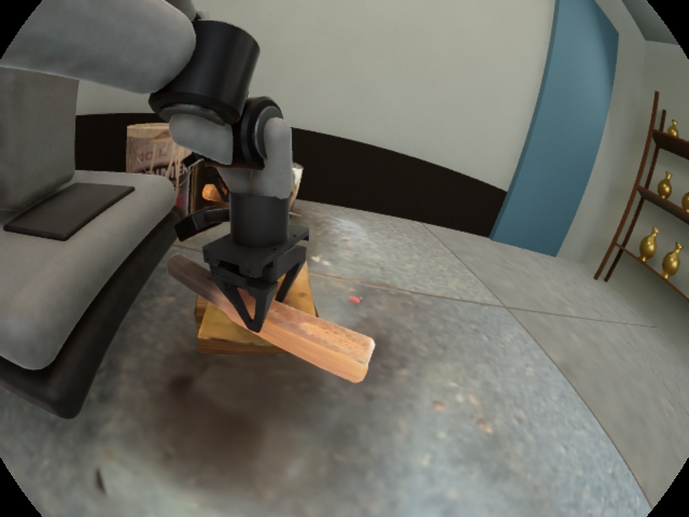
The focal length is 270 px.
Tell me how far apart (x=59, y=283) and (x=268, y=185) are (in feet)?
0.797

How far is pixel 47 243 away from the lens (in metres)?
0.180

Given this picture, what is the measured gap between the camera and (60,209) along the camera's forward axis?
0.762 ft

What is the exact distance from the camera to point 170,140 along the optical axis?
1.839 feet

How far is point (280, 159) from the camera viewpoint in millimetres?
192

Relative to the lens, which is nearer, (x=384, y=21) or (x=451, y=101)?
(x=384, y=21)

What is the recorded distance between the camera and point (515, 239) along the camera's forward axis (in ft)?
4.836

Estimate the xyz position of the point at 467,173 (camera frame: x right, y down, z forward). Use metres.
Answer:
(0.621, -0.426, 1.240)

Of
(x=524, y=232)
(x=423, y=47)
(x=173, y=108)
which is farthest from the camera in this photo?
(x=524, y=232)

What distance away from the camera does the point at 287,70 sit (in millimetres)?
872

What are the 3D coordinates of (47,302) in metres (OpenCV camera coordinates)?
(-0.279, 0.041, 0.145)

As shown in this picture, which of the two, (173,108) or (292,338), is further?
(292,338)

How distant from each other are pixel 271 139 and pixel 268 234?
0.084 m

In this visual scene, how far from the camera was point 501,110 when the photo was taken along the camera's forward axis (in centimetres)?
108.9

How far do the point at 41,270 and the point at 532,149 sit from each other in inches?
70.89

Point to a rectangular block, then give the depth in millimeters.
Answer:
(281,322), 273 millimeters

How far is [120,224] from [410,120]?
3.684 feet

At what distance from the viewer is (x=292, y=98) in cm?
93.5
